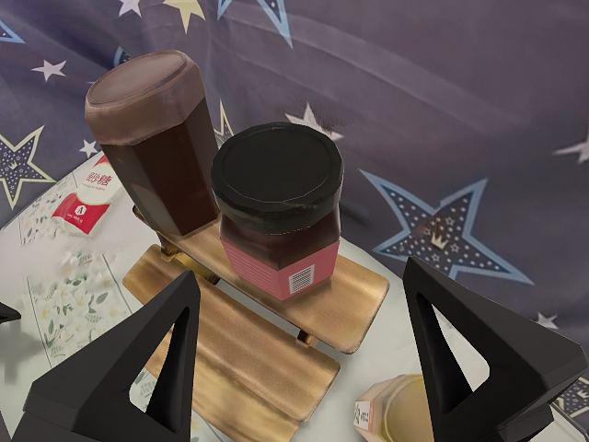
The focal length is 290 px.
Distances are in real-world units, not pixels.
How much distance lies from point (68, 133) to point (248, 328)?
541 mm

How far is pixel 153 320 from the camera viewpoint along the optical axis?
7.3cm

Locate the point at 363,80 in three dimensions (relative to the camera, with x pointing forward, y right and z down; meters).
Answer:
(0.186, 0.050, -0.100)

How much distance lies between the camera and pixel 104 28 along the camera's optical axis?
0.357 meters

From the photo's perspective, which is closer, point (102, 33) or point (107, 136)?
point (107, 136)

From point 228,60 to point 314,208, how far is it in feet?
0.861

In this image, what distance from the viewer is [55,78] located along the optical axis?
350 millimetres

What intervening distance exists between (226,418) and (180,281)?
0.187 meters

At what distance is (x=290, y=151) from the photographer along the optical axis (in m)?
0.120

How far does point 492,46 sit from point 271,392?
25.8cm

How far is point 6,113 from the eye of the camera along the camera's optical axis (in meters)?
0.312

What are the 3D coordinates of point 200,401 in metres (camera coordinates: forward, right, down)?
(0.215, -0.084, 0.161)

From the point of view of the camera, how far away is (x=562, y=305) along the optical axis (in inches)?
6.59

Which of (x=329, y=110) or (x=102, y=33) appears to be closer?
(x=329, y=110)

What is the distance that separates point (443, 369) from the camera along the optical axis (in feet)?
0.282

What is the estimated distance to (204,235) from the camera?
19.8cm

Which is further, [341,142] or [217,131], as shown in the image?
[217,131]
